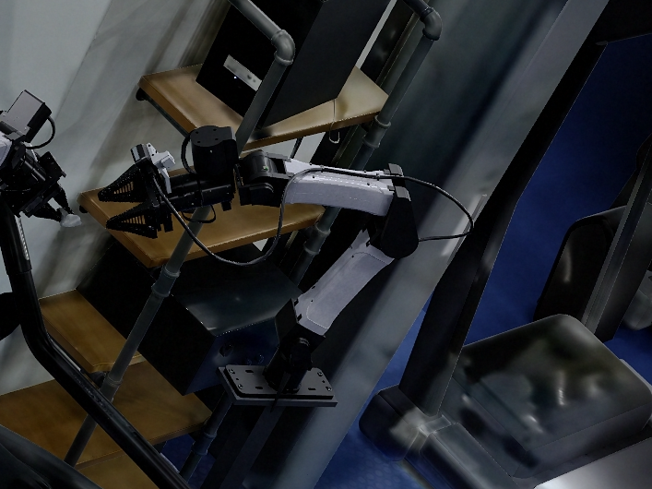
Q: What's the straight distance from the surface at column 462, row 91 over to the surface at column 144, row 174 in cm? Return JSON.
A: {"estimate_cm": 140}
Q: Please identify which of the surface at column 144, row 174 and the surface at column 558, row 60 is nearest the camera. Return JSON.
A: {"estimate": "surface at column 144, row 174"}
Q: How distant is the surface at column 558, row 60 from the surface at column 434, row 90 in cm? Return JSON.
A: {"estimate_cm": 26}
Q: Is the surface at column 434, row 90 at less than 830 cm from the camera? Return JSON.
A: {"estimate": true}
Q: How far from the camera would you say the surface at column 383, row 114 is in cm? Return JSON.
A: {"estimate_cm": 530}
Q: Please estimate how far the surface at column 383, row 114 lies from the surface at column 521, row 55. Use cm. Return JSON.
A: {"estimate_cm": 50}
